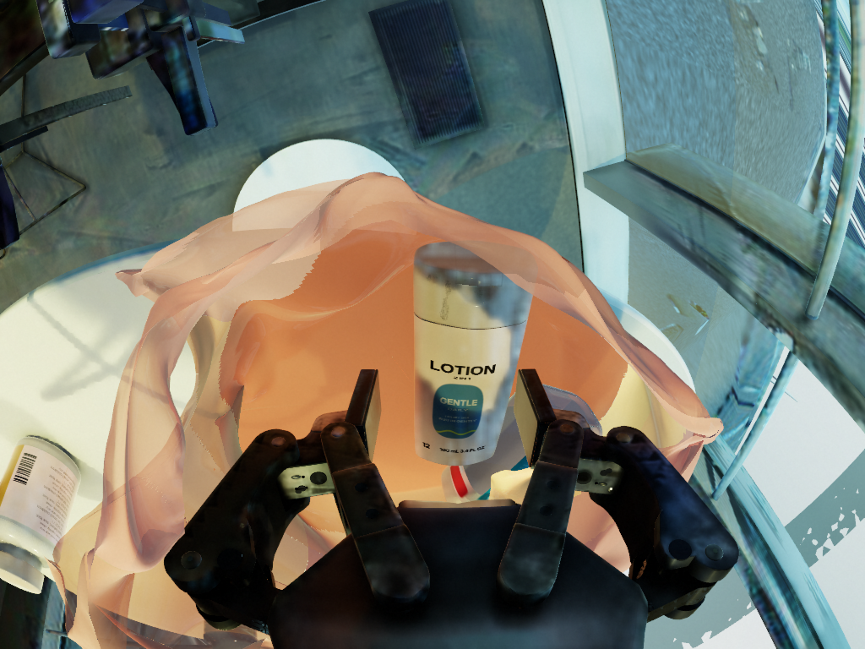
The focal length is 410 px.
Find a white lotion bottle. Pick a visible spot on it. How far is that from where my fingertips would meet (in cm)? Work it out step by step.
Where the fingertips would meet: at (447, 384), depth: about 16.8 cm
White lotion bottle: at (481, 374), depth: about 16.6 cm
Ahead = object depth - fingertip depth = 16.6 - 16.8 = -0.2 cm
Right of the fingertips: about 1.4 cm
Down from the fingertips: about -0.5 cm
Distance = sqrt(ahead^2 + right^2 + down^2) = sqrt((-0.2)^2 + 1.4^2 + (-0.5)^2) = 1.5 cm
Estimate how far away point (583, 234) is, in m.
1.431
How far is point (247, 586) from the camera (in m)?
0.074
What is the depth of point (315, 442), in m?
0.122
